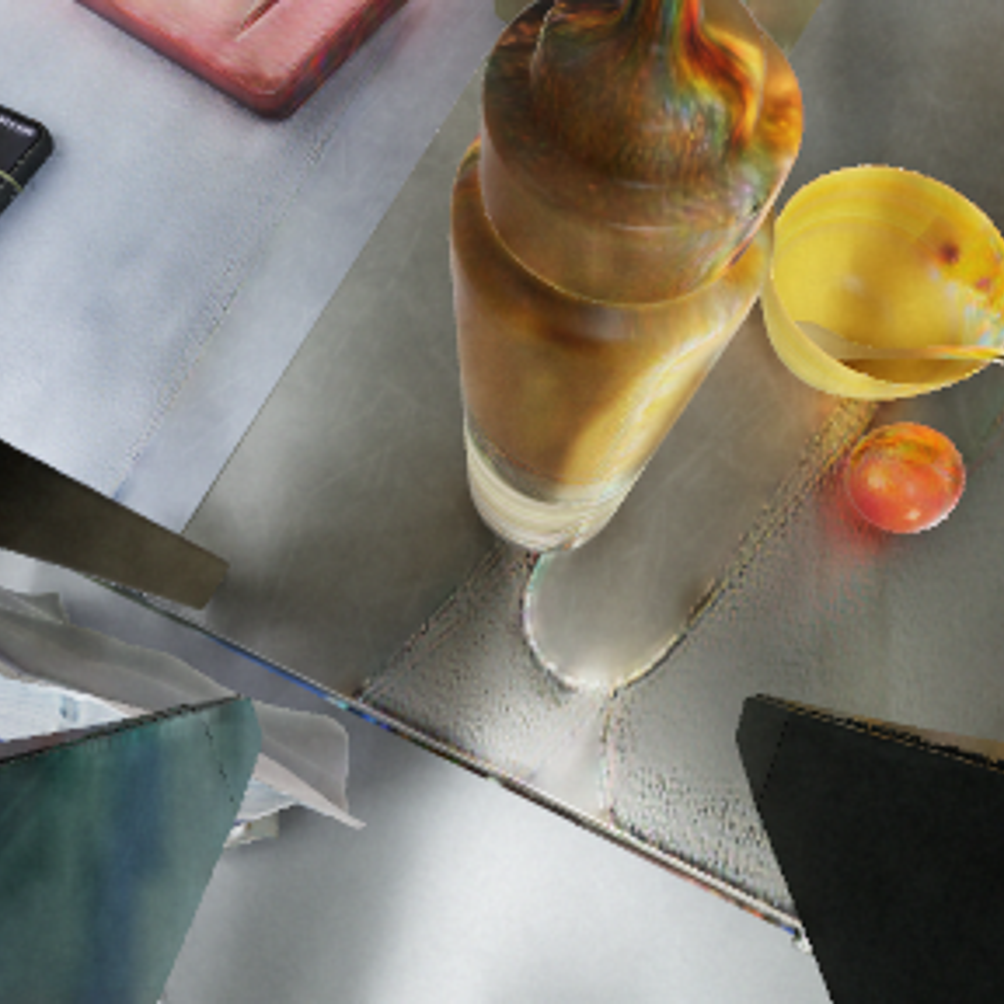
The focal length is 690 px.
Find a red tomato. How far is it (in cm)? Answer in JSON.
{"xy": [901, 496], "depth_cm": 29.9}
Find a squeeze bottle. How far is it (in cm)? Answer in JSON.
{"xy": [563, 406], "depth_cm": 16.1}
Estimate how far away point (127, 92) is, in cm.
40.5
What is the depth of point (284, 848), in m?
0.299
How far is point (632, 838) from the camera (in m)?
0.291
